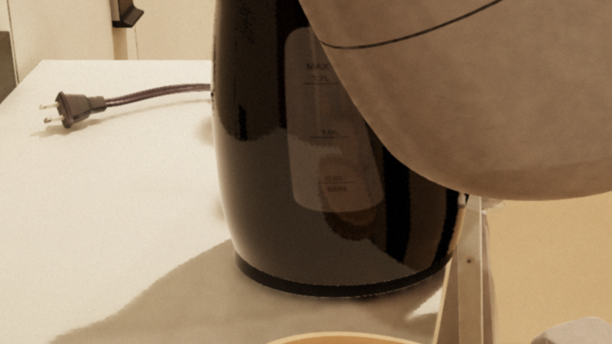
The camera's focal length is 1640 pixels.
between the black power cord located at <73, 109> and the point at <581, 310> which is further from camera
The point at <581, 310>
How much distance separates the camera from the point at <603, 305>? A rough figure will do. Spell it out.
Two hundred sixty-two centimetres
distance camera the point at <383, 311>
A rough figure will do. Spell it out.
Ninety-nine centimetres
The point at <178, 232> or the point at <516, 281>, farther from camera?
The point at <516, 281>
